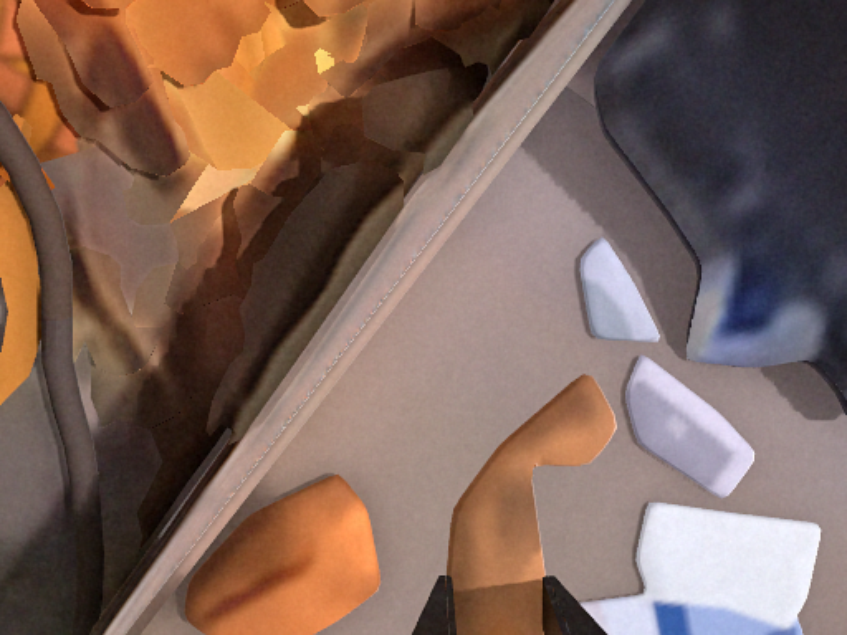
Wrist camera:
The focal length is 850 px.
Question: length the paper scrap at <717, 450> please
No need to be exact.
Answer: about 4 cm

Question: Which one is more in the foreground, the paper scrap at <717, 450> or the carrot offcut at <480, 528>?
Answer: the carrot offcut

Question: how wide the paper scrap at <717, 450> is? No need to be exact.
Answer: about 2 cm

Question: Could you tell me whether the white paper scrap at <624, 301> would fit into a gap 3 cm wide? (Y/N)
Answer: Y

